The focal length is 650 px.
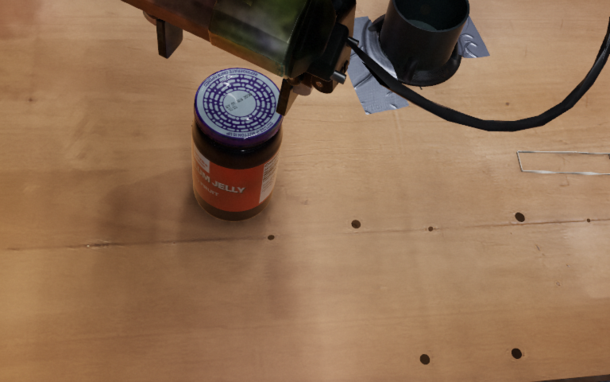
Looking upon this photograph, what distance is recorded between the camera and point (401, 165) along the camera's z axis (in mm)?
628

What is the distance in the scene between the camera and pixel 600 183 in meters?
0.649

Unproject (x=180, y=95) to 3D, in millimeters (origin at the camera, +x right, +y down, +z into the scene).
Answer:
(-121, -93, 635)

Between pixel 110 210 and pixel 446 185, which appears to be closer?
pixel 110 210

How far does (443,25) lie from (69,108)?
1.296 feet

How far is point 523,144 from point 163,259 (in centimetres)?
37.3

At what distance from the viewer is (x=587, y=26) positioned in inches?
29.78

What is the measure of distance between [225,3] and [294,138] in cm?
37.3

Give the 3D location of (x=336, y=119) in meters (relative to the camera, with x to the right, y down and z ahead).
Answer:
(0.031, -0.070, 0.645)

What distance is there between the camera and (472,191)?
2.049 ft

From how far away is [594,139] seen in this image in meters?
0.675

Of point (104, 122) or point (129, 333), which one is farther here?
point (104, 122)

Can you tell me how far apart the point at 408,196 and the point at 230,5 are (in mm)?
386

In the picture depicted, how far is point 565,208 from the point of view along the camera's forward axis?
629mm

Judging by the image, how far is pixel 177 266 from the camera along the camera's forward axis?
21.64 inches

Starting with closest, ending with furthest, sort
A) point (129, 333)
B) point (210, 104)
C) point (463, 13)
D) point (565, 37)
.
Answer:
1. point (210, 104)
2. point (129, 333)
3. point (463, 13)
4. point (565, 37)

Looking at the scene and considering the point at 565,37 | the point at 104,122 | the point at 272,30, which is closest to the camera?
the point at 272,30

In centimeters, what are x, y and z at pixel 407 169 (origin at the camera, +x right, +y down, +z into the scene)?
(9.9, -2.0, 62.7)

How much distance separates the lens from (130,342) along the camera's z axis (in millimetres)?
514

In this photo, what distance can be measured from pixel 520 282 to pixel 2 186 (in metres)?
0.463

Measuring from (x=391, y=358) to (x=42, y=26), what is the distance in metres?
0.466

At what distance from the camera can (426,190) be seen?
24.34 inches

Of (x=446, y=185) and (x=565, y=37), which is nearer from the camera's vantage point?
(x=446, y=185)
